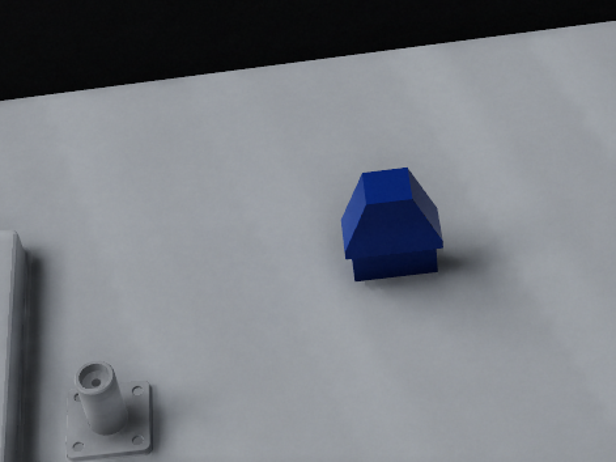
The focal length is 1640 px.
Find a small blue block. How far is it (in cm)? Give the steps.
Pixel: (385, 219)
Edge pixels: (341, 229), (439, 217)
Size in pixels = √((439 − 341)² + (229 − 217)²) = 99 px
Physical size ≈ 2.1 cm
Depth = focal length × physical size / size in pixels = 1640 × 2.1 / 99 = 34.8 cm
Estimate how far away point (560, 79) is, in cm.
38.7
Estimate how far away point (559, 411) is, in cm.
32.8
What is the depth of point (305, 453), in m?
0.330
